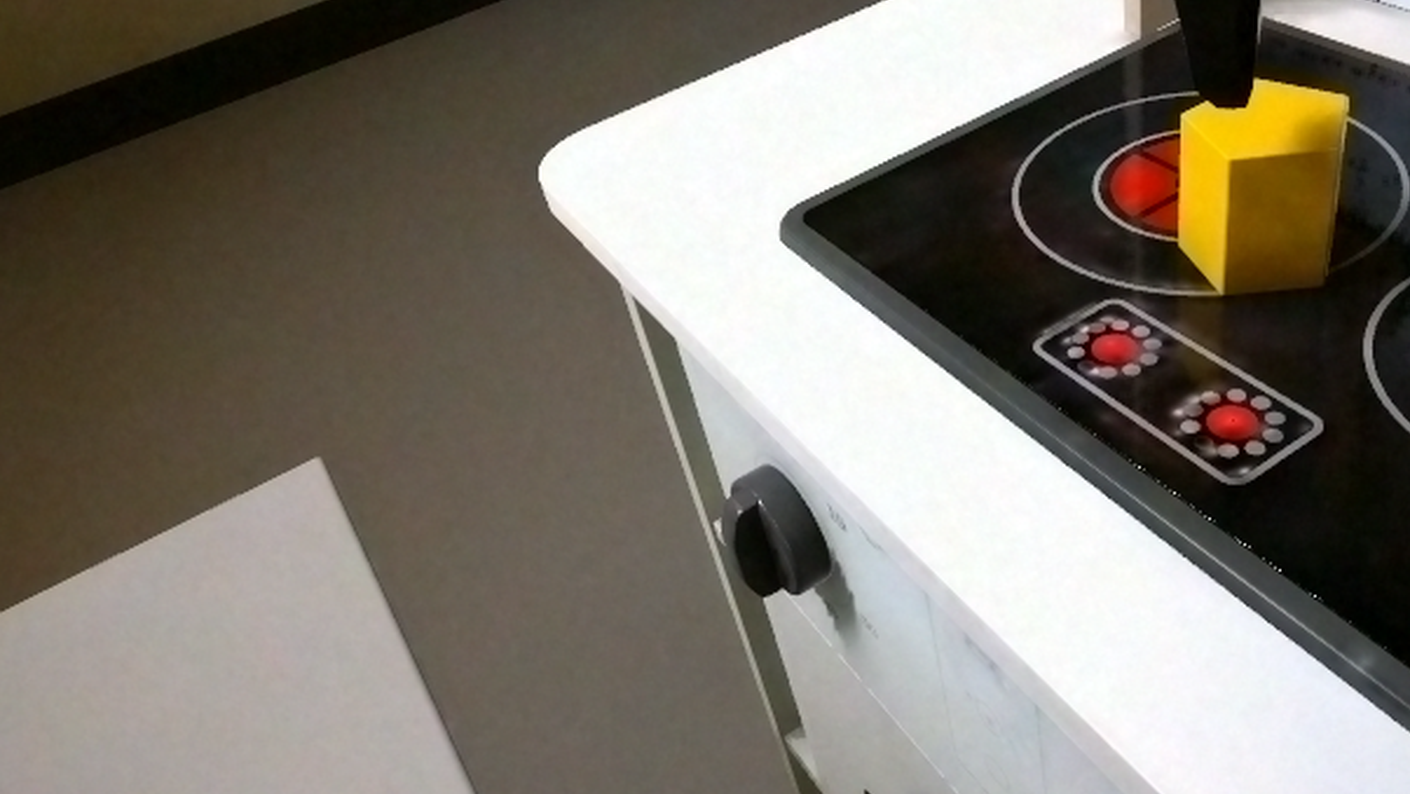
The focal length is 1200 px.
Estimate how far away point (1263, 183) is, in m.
0.278
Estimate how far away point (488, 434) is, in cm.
120.3
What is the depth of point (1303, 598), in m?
0.227
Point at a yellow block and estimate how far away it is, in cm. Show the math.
Position in the image: (1258, 155)
Edge pixels: (1260, 292), (1265, 80)
Apparent size = sqrt((1265 - 1260)^2 + (292 - 80)^2) = 212 px
Actual size: about 5.3 cm
Depth = focal length * actual size / apparent size = 1200 * 5.3 / 212 = 30.0 cm
